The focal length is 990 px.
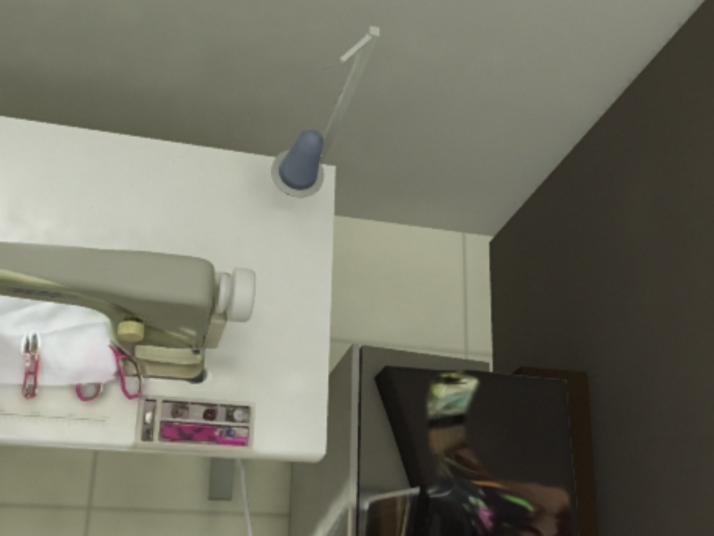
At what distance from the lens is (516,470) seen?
70.27 inches

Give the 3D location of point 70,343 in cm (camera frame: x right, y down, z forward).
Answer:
(-44.7, 11.9, 161.8)

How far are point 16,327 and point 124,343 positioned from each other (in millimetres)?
167

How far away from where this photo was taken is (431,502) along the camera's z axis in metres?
1.772

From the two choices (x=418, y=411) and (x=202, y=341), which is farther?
(x=418, y=411)

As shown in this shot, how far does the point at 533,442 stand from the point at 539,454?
25 mm

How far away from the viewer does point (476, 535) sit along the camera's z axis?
1762 millimetres

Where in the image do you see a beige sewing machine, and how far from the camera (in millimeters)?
(186, 302), 1478 millimeters

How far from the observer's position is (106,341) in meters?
1.631

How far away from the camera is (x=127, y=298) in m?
1.466

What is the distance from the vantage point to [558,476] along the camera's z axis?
1810 mm

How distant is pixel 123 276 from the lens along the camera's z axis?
1.462 meters

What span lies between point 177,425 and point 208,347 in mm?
136

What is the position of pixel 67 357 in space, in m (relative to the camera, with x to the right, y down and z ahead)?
(-0.451, 0.141, 1.614)

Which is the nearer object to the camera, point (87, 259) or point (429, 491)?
point (87, 259)

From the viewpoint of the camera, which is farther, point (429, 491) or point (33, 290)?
point (429, 491)

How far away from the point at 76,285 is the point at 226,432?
36.2 centimetres

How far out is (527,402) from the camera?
185.7 centimetres
